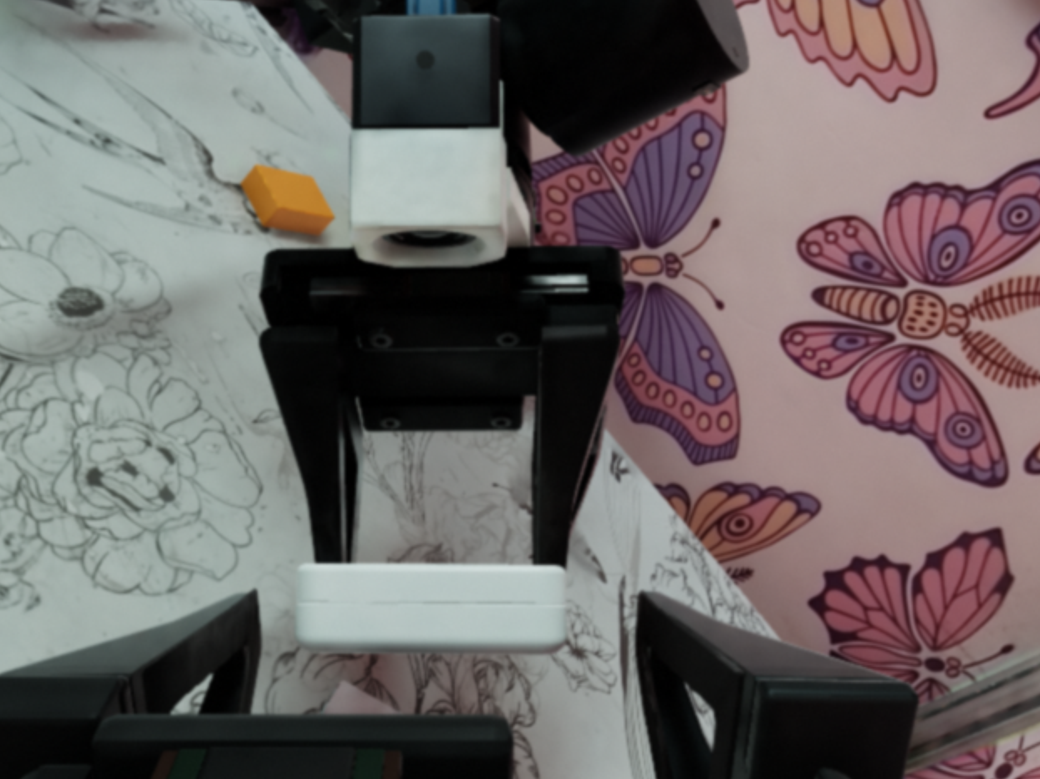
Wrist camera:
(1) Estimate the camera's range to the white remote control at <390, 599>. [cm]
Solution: Approximately 17.7 cm.
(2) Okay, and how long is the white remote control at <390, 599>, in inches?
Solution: Approximately 2.0 in.
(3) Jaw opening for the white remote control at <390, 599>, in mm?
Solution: Approximately 16 mm.
